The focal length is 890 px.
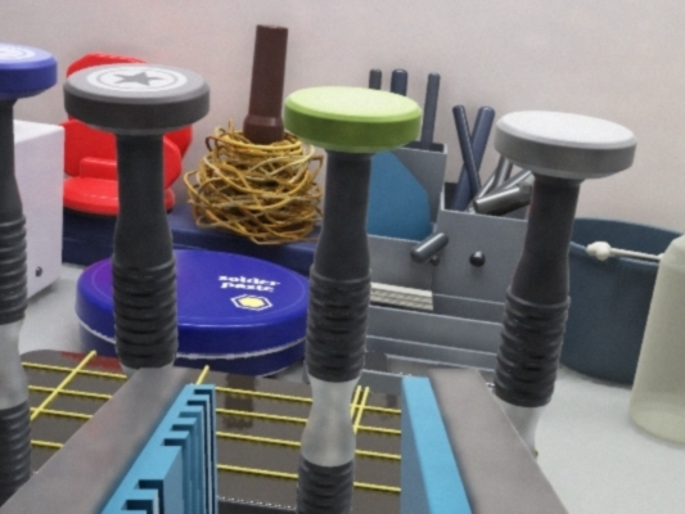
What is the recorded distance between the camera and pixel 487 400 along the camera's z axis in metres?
0.09

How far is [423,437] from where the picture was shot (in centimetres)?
8.1

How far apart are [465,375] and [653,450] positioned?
9.36 inches

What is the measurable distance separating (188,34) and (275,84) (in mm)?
65

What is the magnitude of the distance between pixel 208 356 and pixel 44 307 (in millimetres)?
103

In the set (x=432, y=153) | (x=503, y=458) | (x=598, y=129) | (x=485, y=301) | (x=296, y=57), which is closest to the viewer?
(x=503, y=458)

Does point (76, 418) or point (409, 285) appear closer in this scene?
point (76, 418)

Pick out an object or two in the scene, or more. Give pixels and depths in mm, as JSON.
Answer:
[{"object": "dark brown cylinder", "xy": [264, 102], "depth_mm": 415}, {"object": "squeeze bottle", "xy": [677, 384], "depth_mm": 308}, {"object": "white-capped screwdriver", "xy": [527, 323], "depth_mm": 132}, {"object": "grey-capped screwdriver", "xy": [143, 237], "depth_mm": 128}, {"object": "green-capped screwdriver", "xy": [330, 456], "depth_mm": 143}]

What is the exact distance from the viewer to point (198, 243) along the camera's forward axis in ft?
1.37

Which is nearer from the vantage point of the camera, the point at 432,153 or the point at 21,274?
the point at 21,274

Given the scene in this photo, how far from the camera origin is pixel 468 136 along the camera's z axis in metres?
0.42

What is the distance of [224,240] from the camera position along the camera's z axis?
1.360ft

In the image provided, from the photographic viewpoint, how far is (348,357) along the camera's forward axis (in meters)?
0.14

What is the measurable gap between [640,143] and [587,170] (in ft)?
1.13

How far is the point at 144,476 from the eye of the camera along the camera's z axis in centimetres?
7.4

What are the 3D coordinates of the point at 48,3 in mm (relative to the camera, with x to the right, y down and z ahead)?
(-148, -128, 451)

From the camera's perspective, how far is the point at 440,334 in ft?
1.18

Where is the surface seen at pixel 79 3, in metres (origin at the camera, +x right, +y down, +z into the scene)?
(-0.132, -0.128, 0.449)
